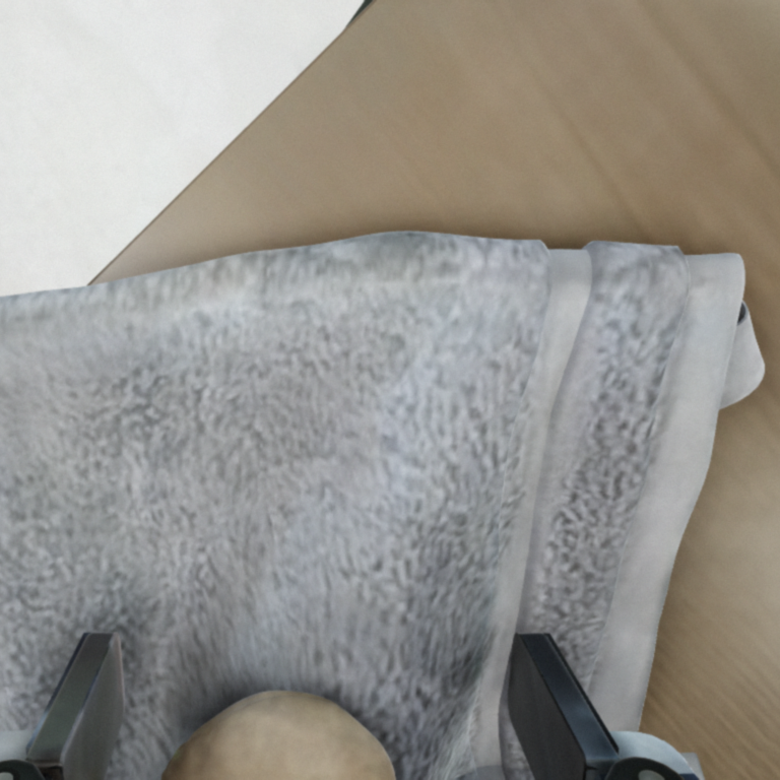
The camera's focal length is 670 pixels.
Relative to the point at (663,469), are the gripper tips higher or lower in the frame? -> lower
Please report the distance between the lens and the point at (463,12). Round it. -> 6 inches
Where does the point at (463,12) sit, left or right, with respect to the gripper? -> right
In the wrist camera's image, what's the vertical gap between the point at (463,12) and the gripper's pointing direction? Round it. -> up by 6 inches
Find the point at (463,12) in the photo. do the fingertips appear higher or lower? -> lower
